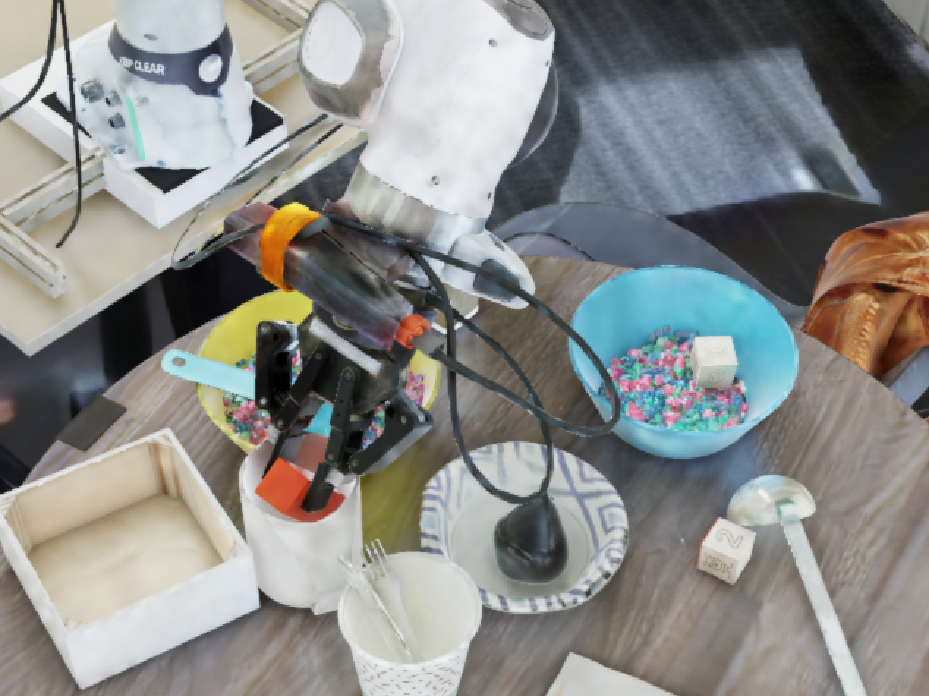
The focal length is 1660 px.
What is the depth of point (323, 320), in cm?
104.8
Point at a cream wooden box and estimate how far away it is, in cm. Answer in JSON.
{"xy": [115, 604], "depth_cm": 114.6}
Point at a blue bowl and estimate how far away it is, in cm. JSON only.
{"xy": [774, 353], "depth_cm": 129.3}
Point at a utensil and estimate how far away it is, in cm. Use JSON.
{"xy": [207, 377], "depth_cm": 119.0}
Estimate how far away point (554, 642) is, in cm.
116.4
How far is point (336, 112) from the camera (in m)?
1.045
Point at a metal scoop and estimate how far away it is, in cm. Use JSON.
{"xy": [750, 501], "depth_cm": 119.9}
